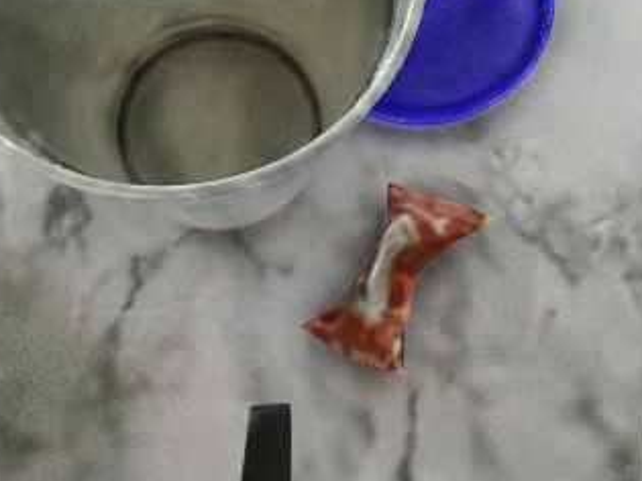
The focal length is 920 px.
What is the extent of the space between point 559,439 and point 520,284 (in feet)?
0.16

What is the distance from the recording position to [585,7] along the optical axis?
30.5 centimetres

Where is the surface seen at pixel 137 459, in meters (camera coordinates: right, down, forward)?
(-0.055, 0.066, 0.278)

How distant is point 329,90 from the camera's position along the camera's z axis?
0.27 metres

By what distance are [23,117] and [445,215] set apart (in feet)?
0.43

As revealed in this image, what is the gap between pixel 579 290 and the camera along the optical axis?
0.29 metres

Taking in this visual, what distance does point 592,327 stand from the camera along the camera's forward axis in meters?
0.29

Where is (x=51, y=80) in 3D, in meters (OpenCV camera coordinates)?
(-0.069, -0.041, 0.234)

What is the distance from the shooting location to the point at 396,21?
18.5 centimetres

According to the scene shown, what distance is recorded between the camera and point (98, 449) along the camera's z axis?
27.8 cm

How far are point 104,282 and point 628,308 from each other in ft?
0.53

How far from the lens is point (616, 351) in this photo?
11.33 inches

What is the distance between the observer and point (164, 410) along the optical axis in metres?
0.28

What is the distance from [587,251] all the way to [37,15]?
177 mm

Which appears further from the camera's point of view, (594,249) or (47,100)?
(594,249)

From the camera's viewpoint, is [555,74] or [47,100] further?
[555,74]

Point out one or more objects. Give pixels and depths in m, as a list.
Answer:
- silver cup [117,23]: 0.265 m
- twisted reddish-brown packet [376,314]: 0.268 m
